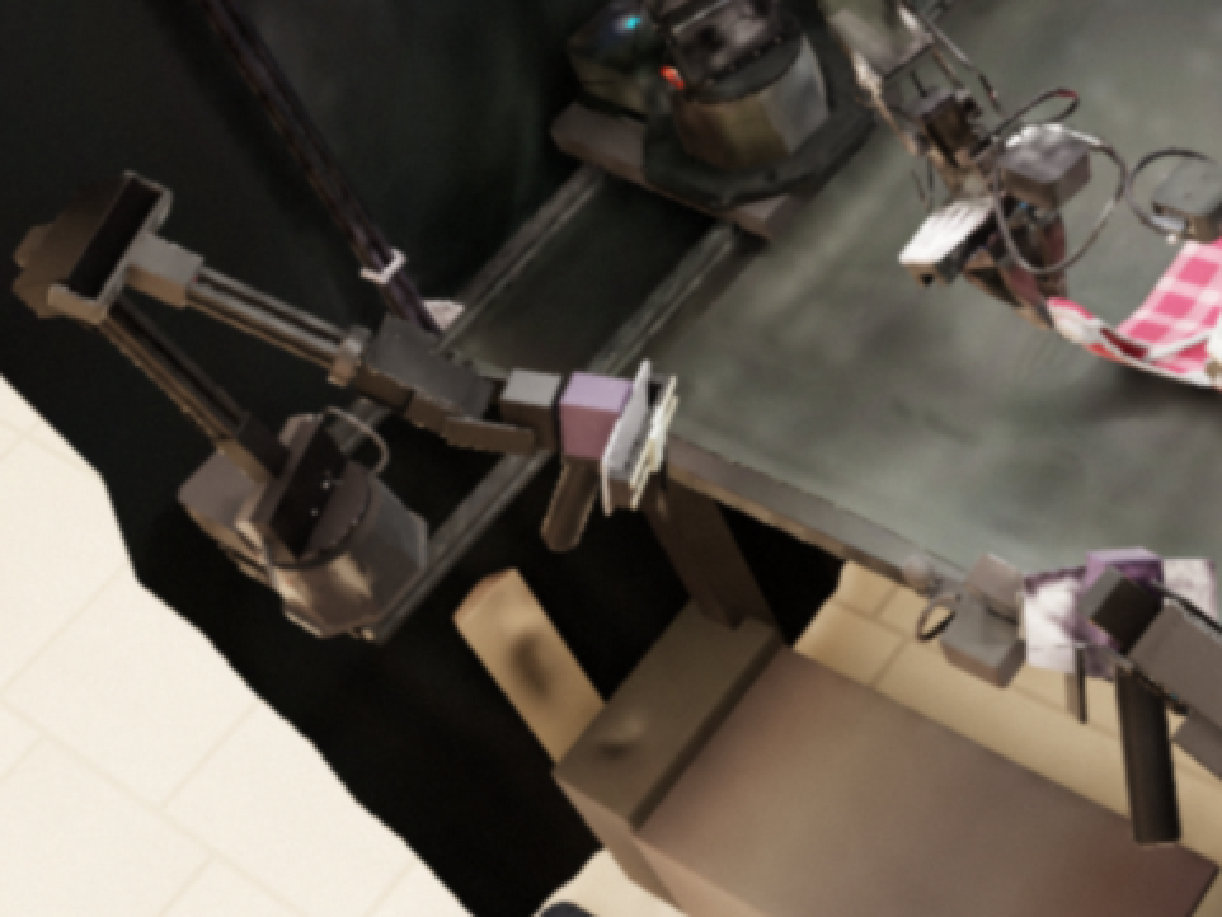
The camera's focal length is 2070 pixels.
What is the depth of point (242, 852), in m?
2.410
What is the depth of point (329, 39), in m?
1.575
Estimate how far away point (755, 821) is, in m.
2.028
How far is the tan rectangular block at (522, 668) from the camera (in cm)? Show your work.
True size ≈ 7.9 cm
Edges: (499, 685), (562, 640)
Size in the image = √((562 - 499)² + (685 - 640)²) = 77 px
Depth = focal length · true size / size in the image = 2070 · 7.9 / 77 = 212.4 cm
